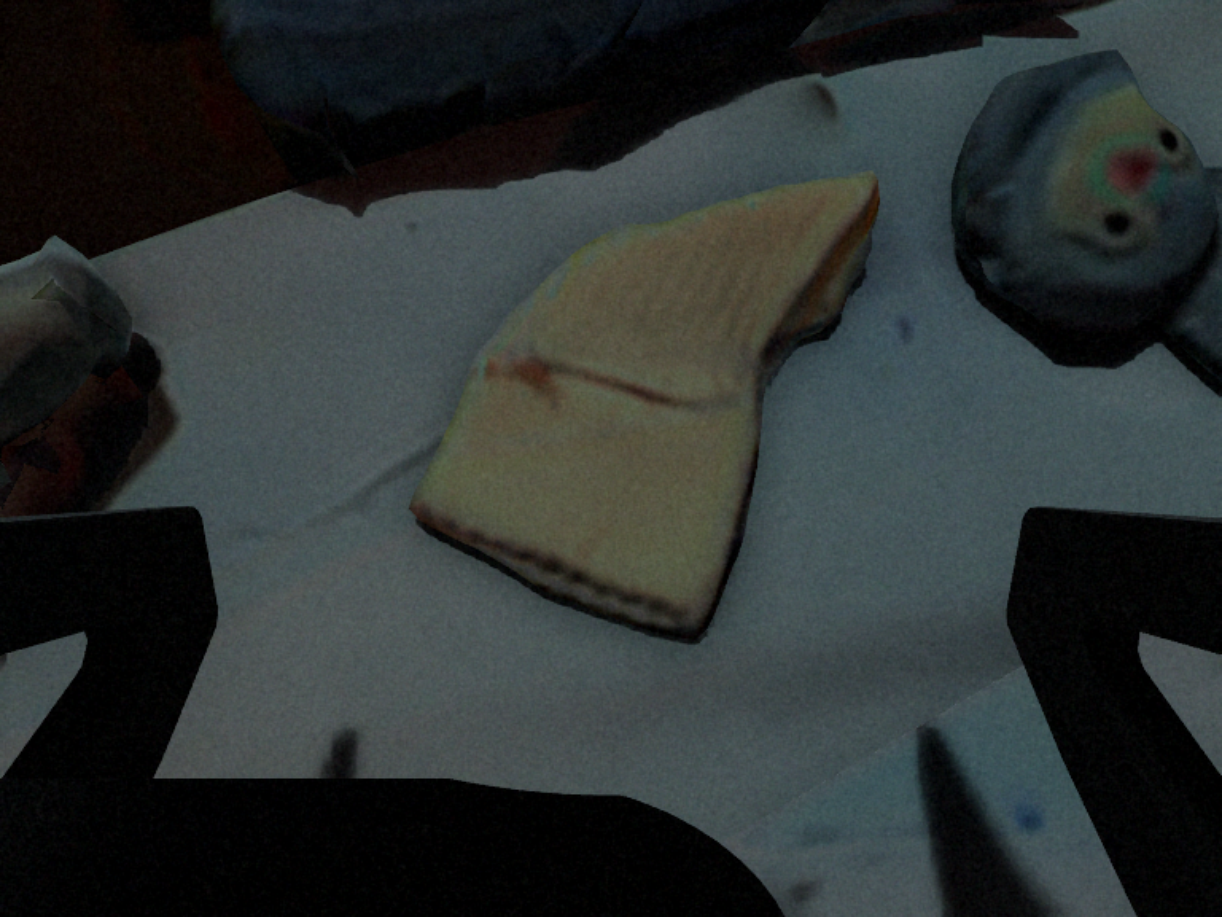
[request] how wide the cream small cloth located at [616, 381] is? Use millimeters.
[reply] roughly 51 millimeters
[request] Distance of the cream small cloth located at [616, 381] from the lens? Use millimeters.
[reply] roughly 167 millimeters
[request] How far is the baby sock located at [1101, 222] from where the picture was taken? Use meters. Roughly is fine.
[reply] roughly 0.16 meters
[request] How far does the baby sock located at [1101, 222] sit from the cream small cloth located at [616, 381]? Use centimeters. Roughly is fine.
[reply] roughly 9 centimeters
